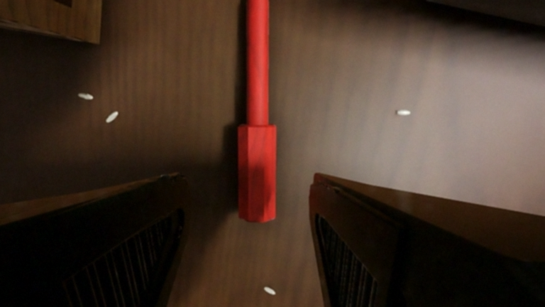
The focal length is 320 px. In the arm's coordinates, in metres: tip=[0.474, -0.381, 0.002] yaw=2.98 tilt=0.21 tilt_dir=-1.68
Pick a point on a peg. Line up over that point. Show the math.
Peg: at (250, 162)
Spot straight below the gripper: (257, 176)
Error right in the picture ≈ -0.003 m
Error up in the picture ≈ 0.006 m
Picture right, in the arm's axes = (cos(yaw), sin(yaw)) = (cos(2.98), sin(2.98)) = (-0.987, 0.161)
Picture up, in the arm's axes = (-sin(yaw), cos(yaw)) = (-0.161, -0.987)
Move = error right × picture right + error up × picture up = -0.003 × (-0.987, 0.161) + 0.006 × (-0.161, -0.987) = (0.002, -0.006) m
Goal = tip + move = (0.474, -0.381) + (0.002, -0.006) = (0.476, -0.387) m
Length of the move = √(0.002² + (-0.006)²) = 0.006 m
Lined up already (within 0.02 m)? 0.006 < 0.02, so yes
